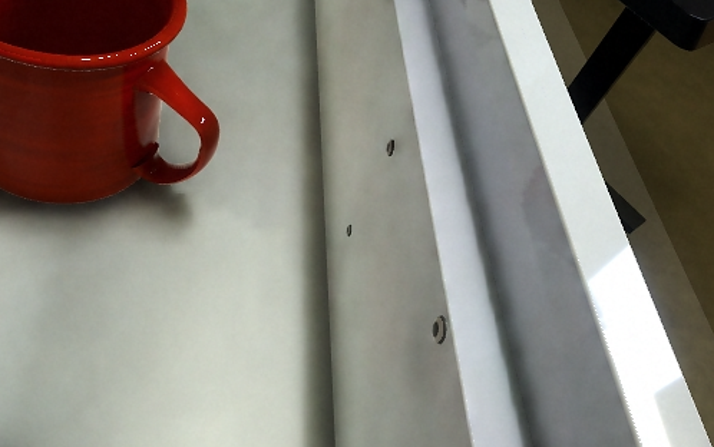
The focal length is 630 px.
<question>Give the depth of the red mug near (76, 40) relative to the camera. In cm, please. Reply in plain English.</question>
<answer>It's roughly 29.7 centimeters from the lens.</answer>
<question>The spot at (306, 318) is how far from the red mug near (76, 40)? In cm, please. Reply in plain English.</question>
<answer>16.8 centimeters or so.</answer>
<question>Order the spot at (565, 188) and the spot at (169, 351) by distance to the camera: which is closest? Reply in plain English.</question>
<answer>That's the spot at (565, 188).</answer>
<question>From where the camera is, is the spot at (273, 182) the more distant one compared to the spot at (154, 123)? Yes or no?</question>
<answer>yes</answer>
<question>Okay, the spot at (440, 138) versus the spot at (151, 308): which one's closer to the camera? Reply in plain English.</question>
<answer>The spot at (440, 138) is nearer the lens.</answer>
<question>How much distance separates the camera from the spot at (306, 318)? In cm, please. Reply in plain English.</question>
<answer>I'd say 27.4 centimeters.</answer>
